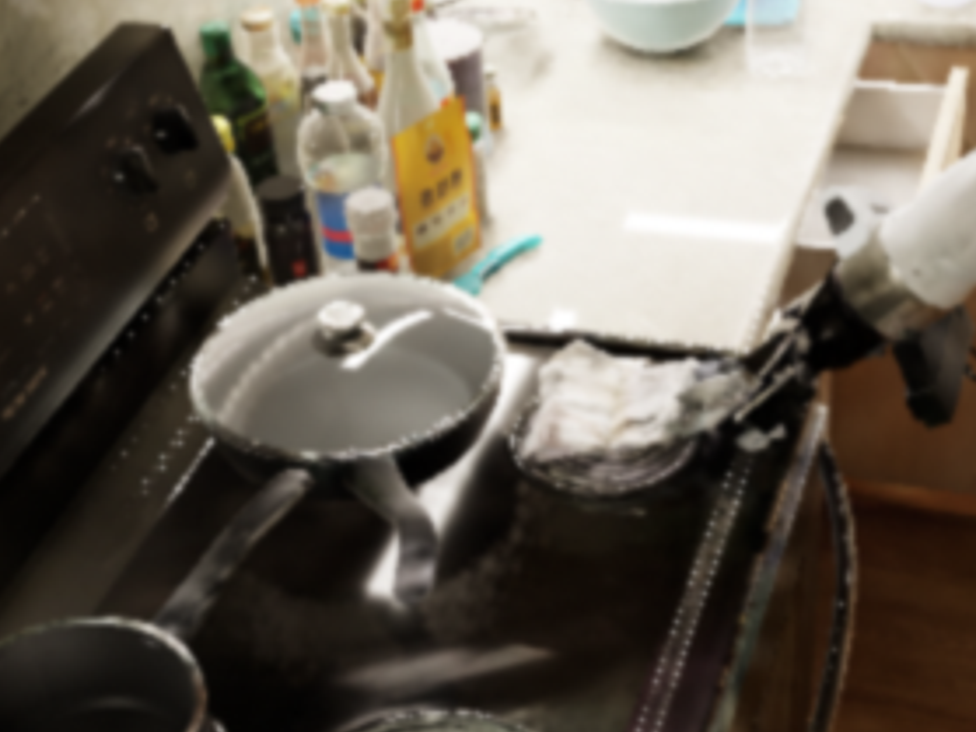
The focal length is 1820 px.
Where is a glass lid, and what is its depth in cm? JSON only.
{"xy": [365, 351], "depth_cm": 153.1}
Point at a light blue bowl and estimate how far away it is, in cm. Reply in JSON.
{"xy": [634, 29], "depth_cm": 215.8}
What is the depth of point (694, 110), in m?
2.099
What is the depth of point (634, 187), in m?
1.980
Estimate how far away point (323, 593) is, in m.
1.457
